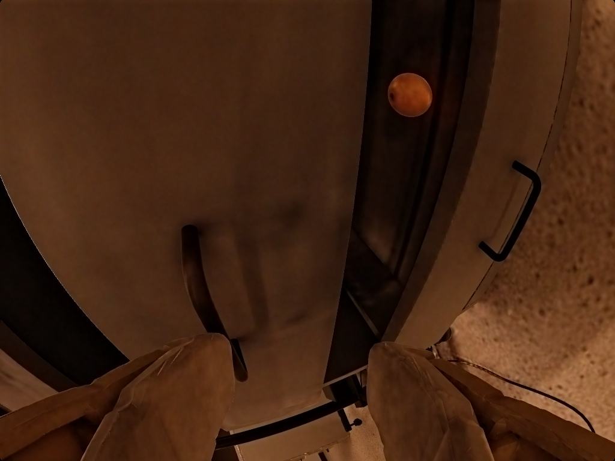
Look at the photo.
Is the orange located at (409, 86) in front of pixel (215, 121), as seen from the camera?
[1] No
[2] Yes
1

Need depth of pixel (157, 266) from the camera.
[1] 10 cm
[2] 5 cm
1

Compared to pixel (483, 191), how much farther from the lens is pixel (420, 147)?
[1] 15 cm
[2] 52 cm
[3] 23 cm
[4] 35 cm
1

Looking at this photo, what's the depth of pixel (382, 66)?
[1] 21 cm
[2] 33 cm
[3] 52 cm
2

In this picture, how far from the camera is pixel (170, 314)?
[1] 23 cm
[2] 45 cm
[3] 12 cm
3

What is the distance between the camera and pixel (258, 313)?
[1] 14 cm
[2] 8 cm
1

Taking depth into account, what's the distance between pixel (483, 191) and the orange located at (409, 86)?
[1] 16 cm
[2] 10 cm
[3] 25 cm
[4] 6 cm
1

